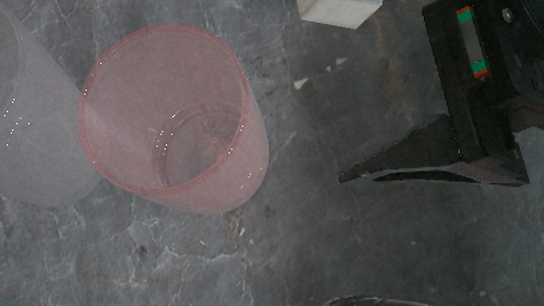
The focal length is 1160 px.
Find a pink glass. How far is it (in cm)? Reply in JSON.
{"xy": [194, 108], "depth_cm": 63.0}
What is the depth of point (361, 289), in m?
0.584
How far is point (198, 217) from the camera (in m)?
0.622
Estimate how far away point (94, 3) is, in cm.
68.3
